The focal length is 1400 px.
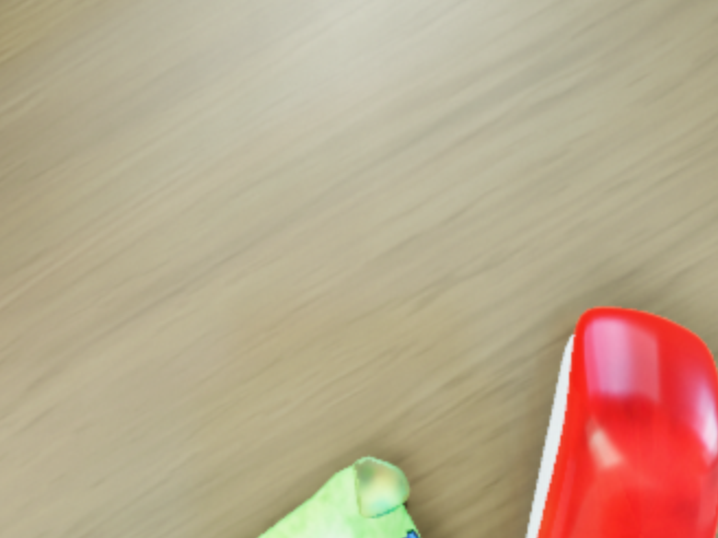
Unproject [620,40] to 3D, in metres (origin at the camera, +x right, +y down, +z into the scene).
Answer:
(0.049, -0.043, 0.268)

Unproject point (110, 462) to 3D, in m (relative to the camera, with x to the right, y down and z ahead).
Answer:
(-0.047, 0.037, 0.263)

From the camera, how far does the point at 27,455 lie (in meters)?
0.26

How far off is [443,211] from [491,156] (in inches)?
0.54

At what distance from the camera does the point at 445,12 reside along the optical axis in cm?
26.8

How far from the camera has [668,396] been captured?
9.43 inches

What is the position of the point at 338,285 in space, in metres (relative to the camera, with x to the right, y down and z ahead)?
(-0.004, 0.003, 0.265)

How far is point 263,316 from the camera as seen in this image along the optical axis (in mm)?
265

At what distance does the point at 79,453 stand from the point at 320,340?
0.166 feet

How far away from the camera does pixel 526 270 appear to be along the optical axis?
0.871 ft

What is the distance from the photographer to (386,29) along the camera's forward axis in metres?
0.27

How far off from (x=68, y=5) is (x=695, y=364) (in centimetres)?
13.4

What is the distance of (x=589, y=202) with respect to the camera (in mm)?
266

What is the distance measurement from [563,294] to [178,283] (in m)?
0.07

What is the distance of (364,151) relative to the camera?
0.874ft

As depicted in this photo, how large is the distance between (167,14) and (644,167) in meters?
0.10

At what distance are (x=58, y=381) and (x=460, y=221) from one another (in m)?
0.08

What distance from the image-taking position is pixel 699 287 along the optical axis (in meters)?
0.27
